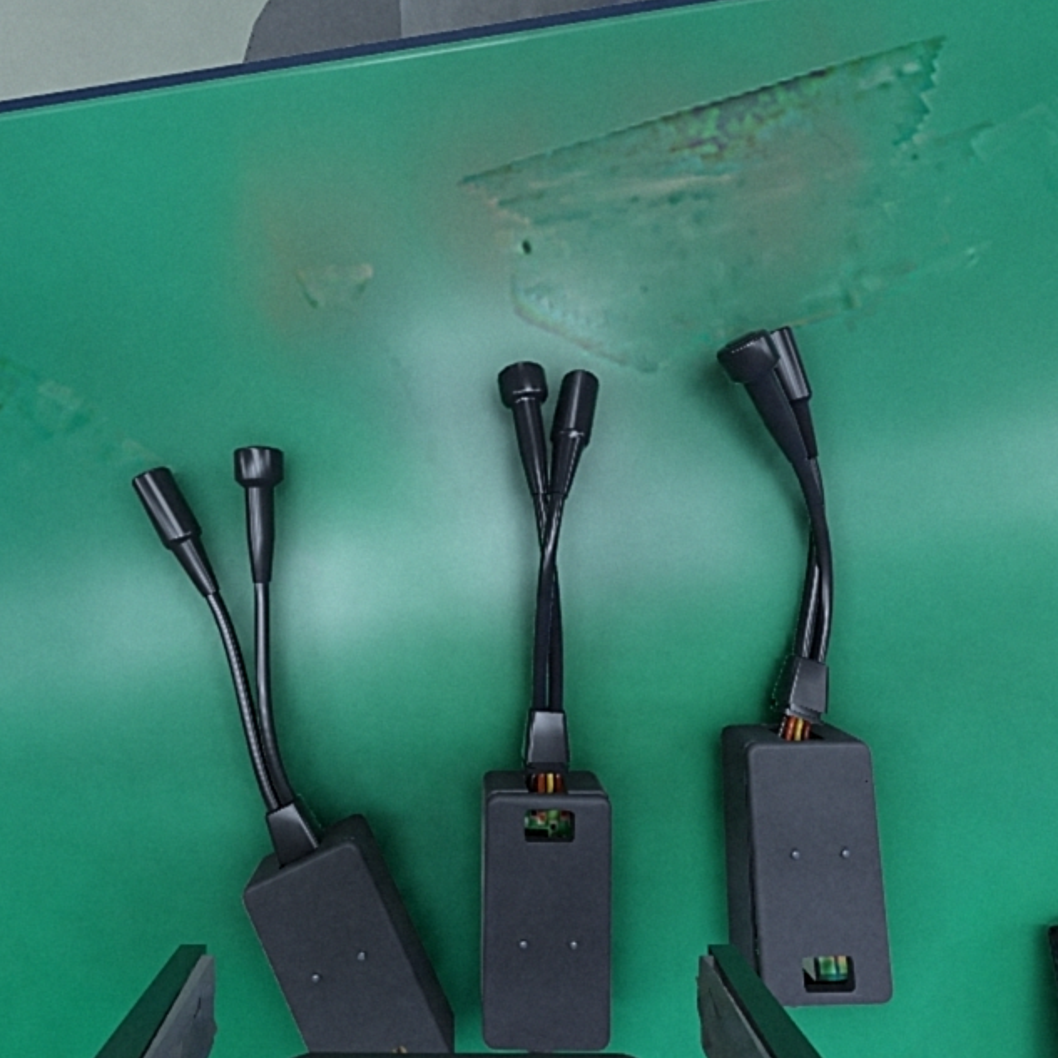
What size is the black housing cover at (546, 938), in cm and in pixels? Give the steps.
True size ≈ 6.8 cm
Edge pixels: (546, 792), (546, 1051)
Size in pixels = 1051 - 792 = 259 px
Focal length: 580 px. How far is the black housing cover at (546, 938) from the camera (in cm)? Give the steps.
Depth = focal length * true size / size in pixels = 580 * 6.8 / 259 = 15.2 cm
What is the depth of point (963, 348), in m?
0.18
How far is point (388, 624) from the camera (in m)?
0.18
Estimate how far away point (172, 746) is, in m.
0.18
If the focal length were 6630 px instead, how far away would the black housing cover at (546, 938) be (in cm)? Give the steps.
Depth = focal length * true size / size in pixels = 6630 * 6.8 / 259 = 174.1 cm
